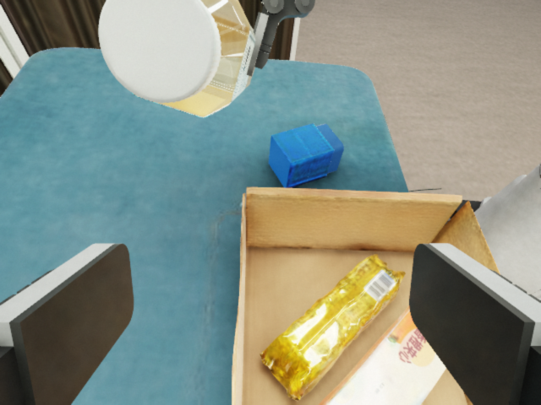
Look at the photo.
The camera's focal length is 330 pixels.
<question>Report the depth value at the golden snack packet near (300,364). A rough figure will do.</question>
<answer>approximately 13 inches</answer>
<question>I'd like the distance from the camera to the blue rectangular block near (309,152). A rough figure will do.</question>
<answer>approximately 19 inches</answer>
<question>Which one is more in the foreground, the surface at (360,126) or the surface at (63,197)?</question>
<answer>the surface at (63,197)</answer>
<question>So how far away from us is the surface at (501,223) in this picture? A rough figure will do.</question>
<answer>approximately 16 inches</answer>
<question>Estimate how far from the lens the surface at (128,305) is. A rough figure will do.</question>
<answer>approximately 3 inches</answer>
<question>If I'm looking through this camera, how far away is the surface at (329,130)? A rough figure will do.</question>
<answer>approximately 20 inches</answer>
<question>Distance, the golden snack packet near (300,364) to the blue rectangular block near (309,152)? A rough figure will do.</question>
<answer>approximately 11 inches</answer>
